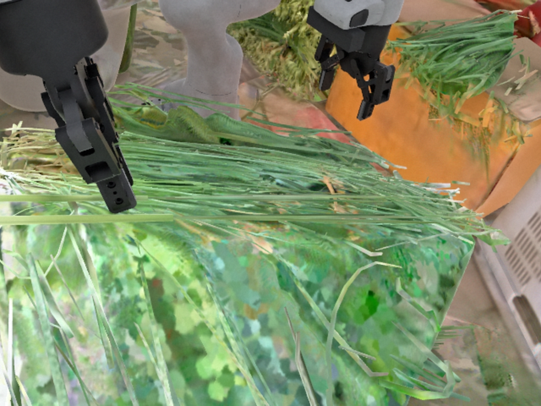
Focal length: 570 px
**Question:** The chives at (x=480, y=63) vs the spot at pixel (x=111, y=196): is the first one nearer the camera?
**Answer:** No

**Question:** The spot at pixel (x=254, y=92) vs the green onion stalk at (x=299, y=198): is the first one nearer the camera?
**Answer:** No

**Question:** The spot at pixel (x=74, y=246) vs the spot at pixel (x=209, y=27): is the first one nearer the camera?
**Answer:** Yes

**Question:** The spot at pixel (x=272, y=21) vs the spot at pixel (x=302, y=299): is the first one nearer the camera?
**Answer:** No

**Question:** The spot at pixel (x=327, y=388) is how far from the camera? Use cm.
**Answer:** 46.7 cm.

**Question:** Q: distance between the chives at (x=480, y=63) and the green onion stalk at (x=299, y=198)? Use cm.
**Answer:** 74.8 cm or so.

